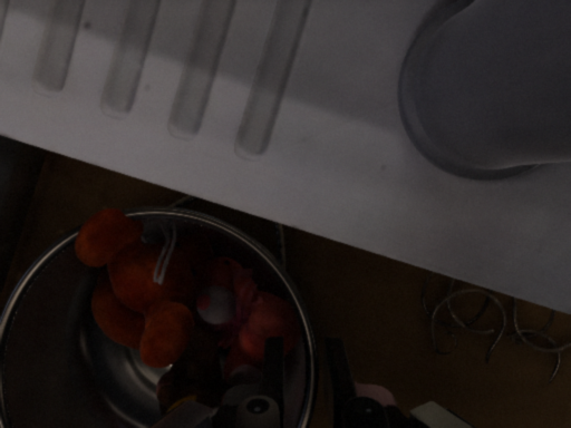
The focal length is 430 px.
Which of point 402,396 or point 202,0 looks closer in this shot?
point 202,0

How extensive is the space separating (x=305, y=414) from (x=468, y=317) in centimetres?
10.6

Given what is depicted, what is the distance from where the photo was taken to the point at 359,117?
0.112 m

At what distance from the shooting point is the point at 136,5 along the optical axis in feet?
0.360

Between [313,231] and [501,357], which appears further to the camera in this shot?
[501,357]

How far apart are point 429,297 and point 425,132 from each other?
0.423 ft

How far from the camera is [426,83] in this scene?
3.92 inches

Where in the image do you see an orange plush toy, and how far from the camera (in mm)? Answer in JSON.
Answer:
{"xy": [152, 298], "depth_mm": 162}

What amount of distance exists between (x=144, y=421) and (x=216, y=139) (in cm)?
16.7

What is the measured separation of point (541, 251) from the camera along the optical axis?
0.117 metres

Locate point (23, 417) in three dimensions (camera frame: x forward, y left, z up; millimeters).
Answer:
(163, 100, -78)

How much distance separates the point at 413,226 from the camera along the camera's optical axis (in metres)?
0.116

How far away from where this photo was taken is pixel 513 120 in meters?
0.072

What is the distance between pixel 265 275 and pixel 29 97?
5.29 inches

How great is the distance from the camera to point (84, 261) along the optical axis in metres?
0.156

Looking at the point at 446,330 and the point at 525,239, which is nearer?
the point at 525,239

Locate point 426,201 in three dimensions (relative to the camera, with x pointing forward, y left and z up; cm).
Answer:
(11.5, -3.8, 0.3)

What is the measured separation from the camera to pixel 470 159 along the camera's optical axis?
10.3 centimetres
